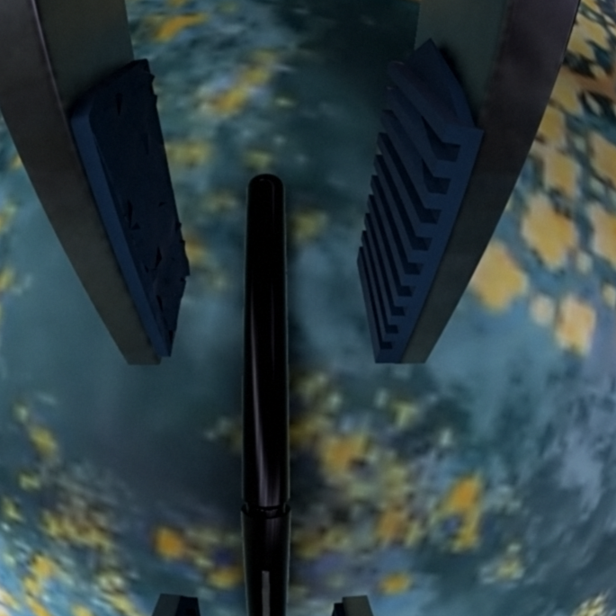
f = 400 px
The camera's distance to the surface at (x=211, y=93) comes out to 10.2 centimeters.
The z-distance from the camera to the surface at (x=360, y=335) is 10.0 centimeters.
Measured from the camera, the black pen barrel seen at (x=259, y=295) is 8.8 centimeters away.
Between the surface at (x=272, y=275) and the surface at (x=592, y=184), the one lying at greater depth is the surface at (x=592, y=184).
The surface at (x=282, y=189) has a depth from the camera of 9.4 centimeters.
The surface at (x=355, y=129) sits 10.4 centimeters from the camera.
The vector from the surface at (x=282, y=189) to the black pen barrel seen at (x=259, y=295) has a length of 2.7 centimeters.
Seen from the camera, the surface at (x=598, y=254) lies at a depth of 10.8 centimeters.
